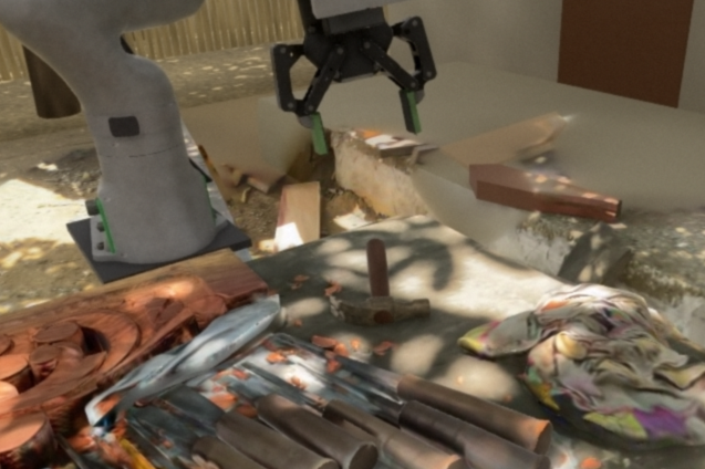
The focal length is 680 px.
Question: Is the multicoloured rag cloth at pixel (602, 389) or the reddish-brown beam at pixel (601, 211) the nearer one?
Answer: the multicoloured rag cloth

